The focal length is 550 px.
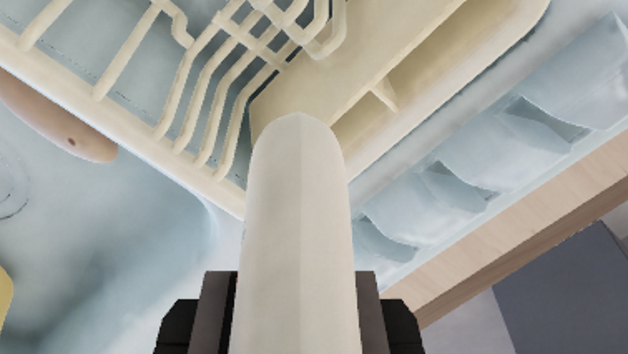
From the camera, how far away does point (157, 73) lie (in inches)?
7.74

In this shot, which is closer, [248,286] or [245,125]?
[248,286]

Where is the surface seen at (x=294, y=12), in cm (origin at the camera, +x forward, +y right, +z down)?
(16.5, -0.6, -5.0)

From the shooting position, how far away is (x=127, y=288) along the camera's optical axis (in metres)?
0.265

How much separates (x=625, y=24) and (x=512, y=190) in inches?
2.28

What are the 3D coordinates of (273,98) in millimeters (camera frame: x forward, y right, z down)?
(203, -15, -29)

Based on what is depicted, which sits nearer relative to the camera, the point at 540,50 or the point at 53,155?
the point at 540,50

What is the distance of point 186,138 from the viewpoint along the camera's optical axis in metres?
0.179

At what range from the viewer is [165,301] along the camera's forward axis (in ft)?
0.761

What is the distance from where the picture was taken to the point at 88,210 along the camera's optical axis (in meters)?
0.271

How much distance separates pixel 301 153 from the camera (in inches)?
4.23

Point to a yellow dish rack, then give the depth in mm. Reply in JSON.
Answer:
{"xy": [429, 25], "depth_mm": 157}

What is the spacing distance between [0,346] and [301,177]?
297 millimetres

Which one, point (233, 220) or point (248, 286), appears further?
point (233, 220)

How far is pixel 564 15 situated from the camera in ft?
0.530

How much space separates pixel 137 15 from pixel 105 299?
14.9cm

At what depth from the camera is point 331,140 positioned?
0.118 metres

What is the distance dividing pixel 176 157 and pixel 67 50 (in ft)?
0.157
